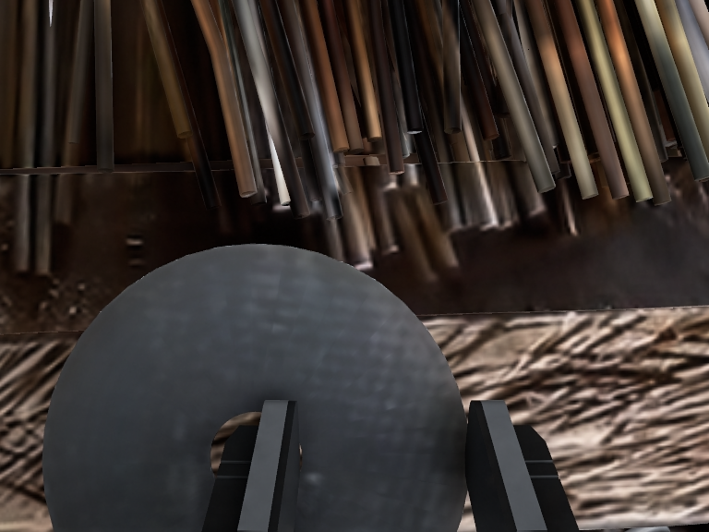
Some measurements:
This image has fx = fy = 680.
[INFO] estimated depth of the spot at pixel (624, 55): 24.2 cm.
[INFO] the rod at (560, 92) distance from viewpoint: 24.1 cm.
[INFO] farther-by the spot at pixel (627, 23) vs the spot at pixel (433, 373): 10.8 cm.
[INFO] the spot at pixel (390, 408) camera distance: 15.4 cm.
